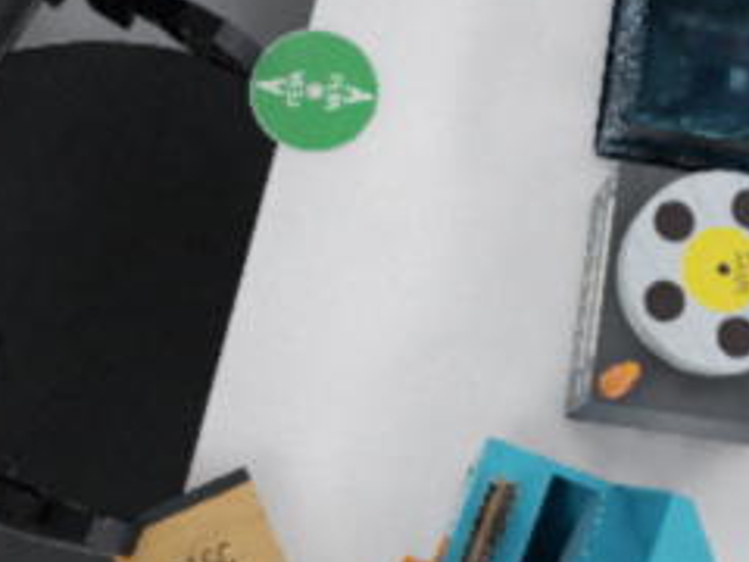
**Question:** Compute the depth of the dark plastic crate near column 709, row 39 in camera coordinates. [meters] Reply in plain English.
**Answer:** Maybe 1.88 metres.

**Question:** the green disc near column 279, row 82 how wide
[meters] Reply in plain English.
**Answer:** I'd put it at 0.12 metres.

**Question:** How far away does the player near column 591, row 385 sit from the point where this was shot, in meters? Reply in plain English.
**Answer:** 1.62 metres, roughly.

